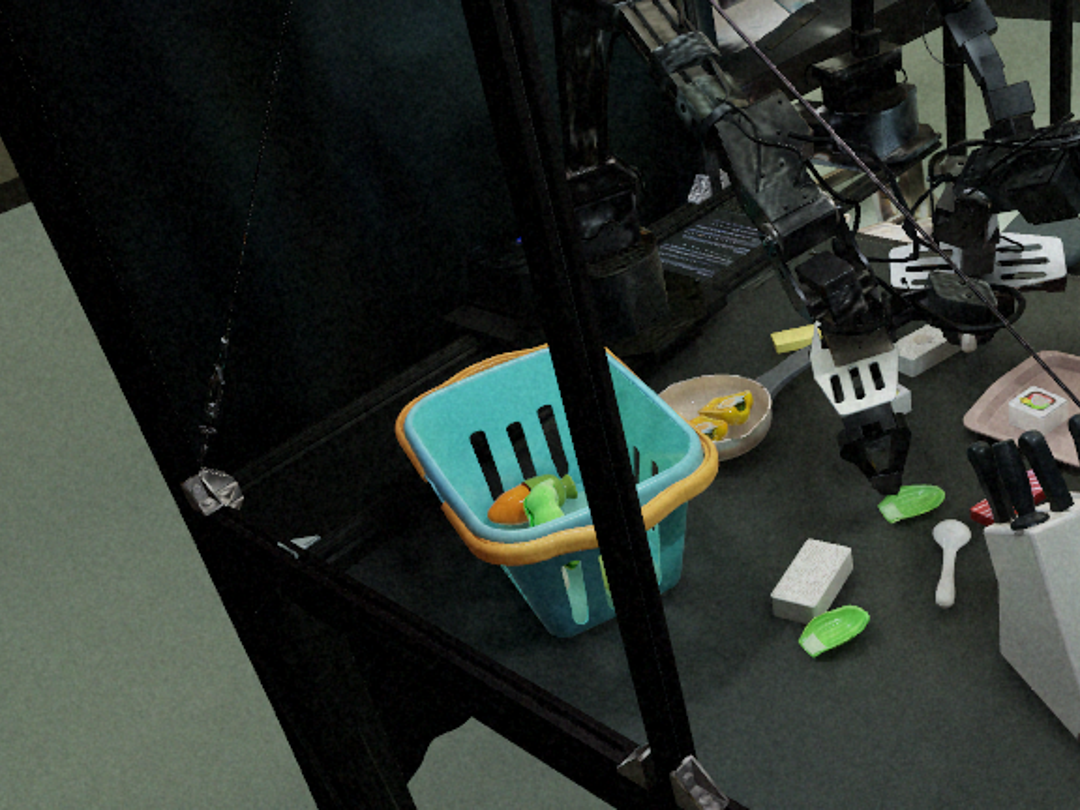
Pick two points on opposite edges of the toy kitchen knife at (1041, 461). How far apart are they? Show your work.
True span ≈ 5.6 cm
Edges: (1026, 431), (1066, 511)
Span in the image = √((1066 - 1026)² + (511 - 431)²) = 89 px
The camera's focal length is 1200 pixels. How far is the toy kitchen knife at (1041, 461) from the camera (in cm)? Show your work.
Distance = focal length · true span / span in the image = 1200 · 5.6 / 89 = 75.5 cm
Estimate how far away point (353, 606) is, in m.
0.96
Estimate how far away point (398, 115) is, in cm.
126.4
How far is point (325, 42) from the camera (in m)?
1.17
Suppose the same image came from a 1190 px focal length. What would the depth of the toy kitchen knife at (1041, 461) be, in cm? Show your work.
Distance = focal length · true span / span in the image = 1190 · 5.6 / 89 = 74.9 cm
